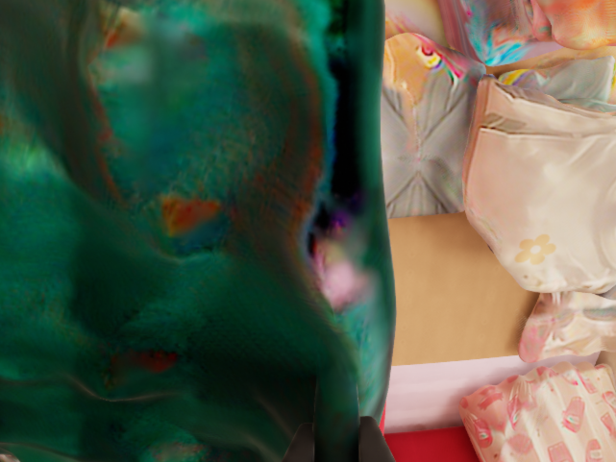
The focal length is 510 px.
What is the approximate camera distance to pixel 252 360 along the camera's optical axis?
0.12 metres

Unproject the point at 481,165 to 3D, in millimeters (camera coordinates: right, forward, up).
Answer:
(145, 405, 56)

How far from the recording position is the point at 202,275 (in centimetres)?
10.7

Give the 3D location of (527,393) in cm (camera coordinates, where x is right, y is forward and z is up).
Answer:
(39.5, 82.5, -29.3)

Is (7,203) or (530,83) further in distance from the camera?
(530,83)

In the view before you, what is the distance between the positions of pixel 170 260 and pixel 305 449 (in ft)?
0.15

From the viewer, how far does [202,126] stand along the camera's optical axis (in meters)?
0.09

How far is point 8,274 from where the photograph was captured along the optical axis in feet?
0.34

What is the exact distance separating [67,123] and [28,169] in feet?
0.04

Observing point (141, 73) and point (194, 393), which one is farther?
point (194, 393)

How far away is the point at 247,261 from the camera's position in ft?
0.34

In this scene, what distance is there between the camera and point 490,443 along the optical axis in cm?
80.9

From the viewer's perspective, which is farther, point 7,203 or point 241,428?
point 241,428

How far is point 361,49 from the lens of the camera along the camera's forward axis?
8.2cm

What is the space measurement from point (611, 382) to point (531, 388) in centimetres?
18.4

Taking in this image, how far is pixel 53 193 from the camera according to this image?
3.65 inches

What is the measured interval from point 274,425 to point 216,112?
7.8 cm

